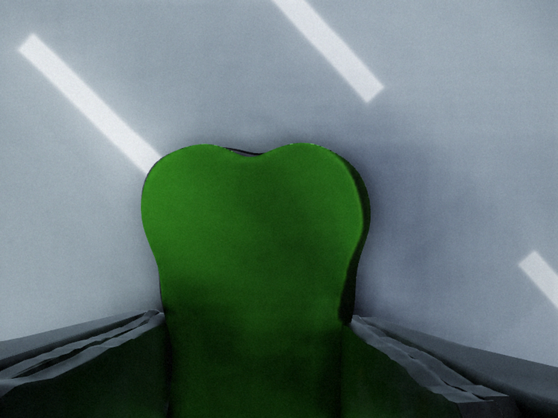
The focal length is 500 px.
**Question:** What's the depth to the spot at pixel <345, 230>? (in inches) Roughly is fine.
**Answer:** Approx. 3 inches

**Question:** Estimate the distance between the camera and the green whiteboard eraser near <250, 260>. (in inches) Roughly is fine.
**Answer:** Approx. 3 inches

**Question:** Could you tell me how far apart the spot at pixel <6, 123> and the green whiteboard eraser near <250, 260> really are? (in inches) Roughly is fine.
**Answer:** Approx. 2 inches

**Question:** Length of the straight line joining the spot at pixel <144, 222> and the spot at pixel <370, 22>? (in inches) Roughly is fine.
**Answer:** Approx. 2 inches

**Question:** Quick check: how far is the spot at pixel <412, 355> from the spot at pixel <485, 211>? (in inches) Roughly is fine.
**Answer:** Approx. 2 inches

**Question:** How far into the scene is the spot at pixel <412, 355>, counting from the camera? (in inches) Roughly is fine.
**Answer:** Approx. 2 inches

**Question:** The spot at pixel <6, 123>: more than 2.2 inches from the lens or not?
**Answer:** Yes

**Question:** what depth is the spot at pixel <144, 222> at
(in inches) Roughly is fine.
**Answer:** Approx. 3 inches

